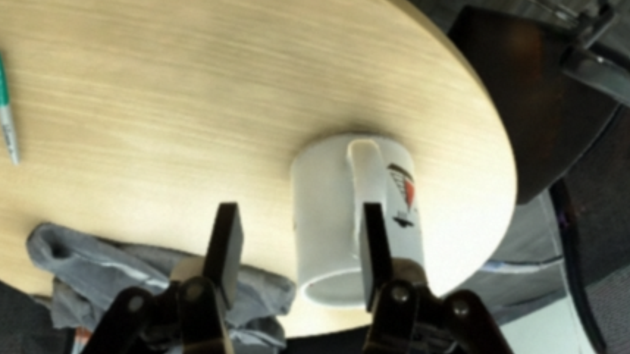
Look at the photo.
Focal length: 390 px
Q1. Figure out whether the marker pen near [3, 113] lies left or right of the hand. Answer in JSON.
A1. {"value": "left"}

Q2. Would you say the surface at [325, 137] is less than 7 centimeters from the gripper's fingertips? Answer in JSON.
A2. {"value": false}

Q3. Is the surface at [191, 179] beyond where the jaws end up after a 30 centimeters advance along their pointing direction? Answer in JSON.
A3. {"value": false}

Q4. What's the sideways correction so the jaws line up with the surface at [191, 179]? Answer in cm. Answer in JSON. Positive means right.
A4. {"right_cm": -10.0}

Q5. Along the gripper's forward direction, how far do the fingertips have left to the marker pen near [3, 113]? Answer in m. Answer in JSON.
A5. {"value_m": 0.096}

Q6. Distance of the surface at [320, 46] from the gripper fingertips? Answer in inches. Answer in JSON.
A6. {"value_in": 4.4}

